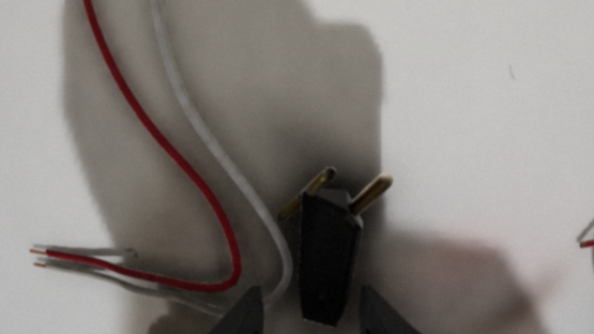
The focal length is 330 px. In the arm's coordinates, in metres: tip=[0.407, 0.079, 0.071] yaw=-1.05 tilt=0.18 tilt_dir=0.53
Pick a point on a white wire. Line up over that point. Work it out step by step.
White wire: at (223, 157)
Where the gripper would land: (311, 289)
Offset right in the image: about -0.029 m
Offset up in the image: about 0.046 m
Image right, in the arm's axes = (cos(yaw), sin(yaw)) = (cos(-1.05), sin(-1.05)) = (0.498, -0.867)
Image up, in the arm's axes = (-sin(yaw), cos(yaw)) = (0.867, 0.498)
Move = offset right * image right + offset up * image up = -0.029 * (0.498, -0.867) + 0.046 * (0.867, 0.498) = (0.025, 0.048) m
Target = tip + move = (0.407, 0.079) + (0.025, 0.048) = (0.432, 0.127) m
Length of the move = sqrt(0.025^2 + 0.048^2) = 0.054 m
Already lined up (within 0.02 m)? 0.054 >= 0.02, so no
